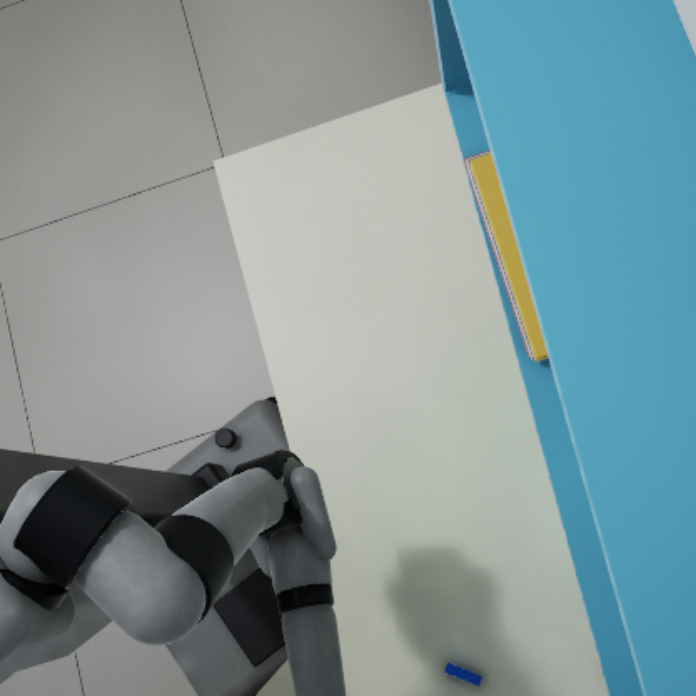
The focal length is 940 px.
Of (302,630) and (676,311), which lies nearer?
(676,311)

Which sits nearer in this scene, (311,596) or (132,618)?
(132,618)

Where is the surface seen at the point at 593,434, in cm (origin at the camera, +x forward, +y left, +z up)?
(54.5, -14.2, -5.0)

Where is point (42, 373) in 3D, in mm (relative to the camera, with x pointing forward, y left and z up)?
(2255, 732, -60)

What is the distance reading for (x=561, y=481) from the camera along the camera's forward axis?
0.884 m

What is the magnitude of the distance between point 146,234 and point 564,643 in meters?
1.442

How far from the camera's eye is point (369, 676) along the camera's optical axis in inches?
50.95

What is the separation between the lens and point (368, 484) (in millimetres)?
1341

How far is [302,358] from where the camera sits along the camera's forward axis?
1.389 metres

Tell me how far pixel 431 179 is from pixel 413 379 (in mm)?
303

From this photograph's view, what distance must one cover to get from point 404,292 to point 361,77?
3.424 feet

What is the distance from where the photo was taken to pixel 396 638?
4.256 feet

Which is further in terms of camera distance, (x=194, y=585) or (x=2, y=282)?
(x=2, y=282)

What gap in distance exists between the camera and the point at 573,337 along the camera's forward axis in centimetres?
55.6

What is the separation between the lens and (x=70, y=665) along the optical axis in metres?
2.118

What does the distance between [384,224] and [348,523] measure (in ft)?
1.448

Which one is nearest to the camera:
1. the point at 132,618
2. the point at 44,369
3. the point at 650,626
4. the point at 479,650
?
the point at 650,626

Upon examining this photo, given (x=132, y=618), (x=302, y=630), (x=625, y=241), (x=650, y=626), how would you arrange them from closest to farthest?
1. (x=650, y=626)
2. (x=625, y=241)
3. (x=132, y=618)
4. (x=302, y=630)

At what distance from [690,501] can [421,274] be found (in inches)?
34.57

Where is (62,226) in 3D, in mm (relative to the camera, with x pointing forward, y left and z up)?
(2315, 703, 300)

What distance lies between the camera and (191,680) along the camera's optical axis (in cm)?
188.7

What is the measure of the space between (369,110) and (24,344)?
1.221 meters

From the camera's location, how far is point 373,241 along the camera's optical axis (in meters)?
1.403
